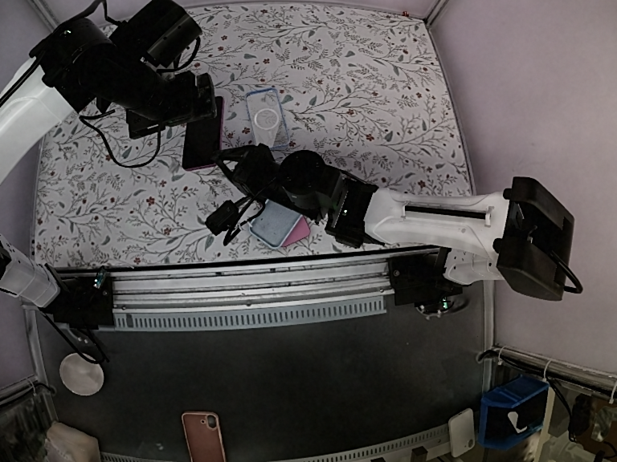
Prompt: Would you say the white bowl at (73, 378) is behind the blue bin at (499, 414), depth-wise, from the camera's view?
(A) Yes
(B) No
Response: B

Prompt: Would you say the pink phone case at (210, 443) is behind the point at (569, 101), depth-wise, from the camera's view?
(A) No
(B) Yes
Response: B

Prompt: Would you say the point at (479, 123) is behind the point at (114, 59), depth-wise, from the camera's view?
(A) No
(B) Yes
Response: B

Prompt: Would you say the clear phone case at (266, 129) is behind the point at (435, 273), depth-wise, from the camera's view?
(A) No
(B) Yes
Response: B

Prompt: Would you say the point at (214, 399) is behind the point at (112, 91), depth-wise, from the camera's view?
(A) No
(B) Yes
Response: B

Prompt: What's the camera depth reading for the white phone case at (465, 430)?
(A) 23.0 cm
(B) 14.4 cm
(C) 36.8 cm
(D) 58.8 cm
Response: D

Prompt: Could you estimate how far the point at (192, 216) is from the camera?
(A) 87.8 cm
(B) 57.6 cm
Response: B

